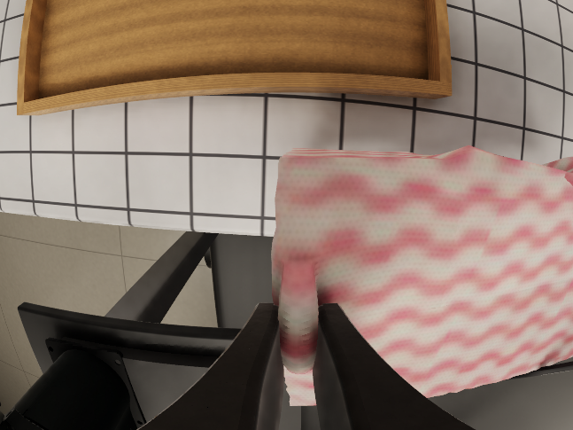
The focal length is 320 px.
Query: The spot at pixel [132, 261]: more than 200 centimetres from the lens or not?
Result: nope
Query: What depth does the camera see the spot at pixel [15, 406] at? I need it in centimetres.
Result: roughly 13.4 centimetres
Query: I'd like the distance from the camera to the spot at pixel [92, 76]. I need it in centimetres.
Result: roughly 17.7 centimetres
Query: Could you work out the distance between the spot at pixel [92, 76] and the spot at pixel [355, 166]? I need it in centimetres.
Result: roughly 19.3 centimetres
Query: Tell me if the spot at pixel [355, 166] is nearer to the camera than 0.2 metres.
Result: yep
